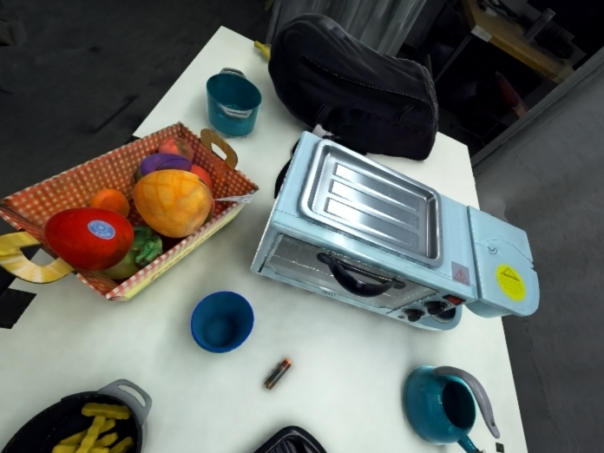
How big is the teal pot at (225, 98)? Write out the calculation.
Real span: about 15.0 cm
Edges: (234, 68), (234, 136)
Apparent span = 136 - 68 = 68 px
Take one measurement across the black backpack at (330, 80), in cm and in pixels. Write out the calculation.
Real span: about 47.6 cm
Edges: (270, 50), (435, 134)
Apparent span = sqrt((435 - 270)^2 + (134 - 50)^2) = 185 px
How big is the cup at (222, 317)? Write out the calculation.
Real span: about 8.3 cm
Edges: (222, 291), (222, 351)
Apparent span = 351 - 291 = 60 px
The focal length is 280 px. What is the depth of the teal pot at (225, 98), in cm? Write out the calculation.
Depth = focal length * real span / apparent span = 280 * 15.0 / 68 = 61.8 cm
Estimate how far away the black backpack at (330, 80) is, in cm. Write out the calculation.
Depth = focal length * real span / apparent span = 280 * 47.6 / 185 = 72.0 cm
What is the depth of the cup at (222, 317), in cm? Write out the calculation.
Depth = focal length * real span / apparent span = 280 * 8.3 / 60 = 38.7 cm
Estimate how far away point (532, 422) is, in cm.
89.6
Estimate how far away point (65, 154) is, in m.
1.228
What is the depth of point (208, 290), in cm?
46.4
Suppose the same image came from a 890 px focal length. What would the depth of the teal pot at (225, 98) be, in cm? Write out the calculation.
Depth = focal length * real span / apparent span = 890 * 15.0 / 68 = 196.3 cm
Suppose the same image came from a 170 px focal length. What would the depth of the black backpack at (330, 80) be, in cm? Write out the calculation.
Depth = focal length * real span / apparent span = 170 * 47.6 / 185 = 43.7 cm
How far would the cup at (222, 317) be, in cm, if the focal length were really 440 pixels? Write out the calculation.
Depth = focal length * real span / apparent span = 440 * 8.3 / 60 = 60.9 cm
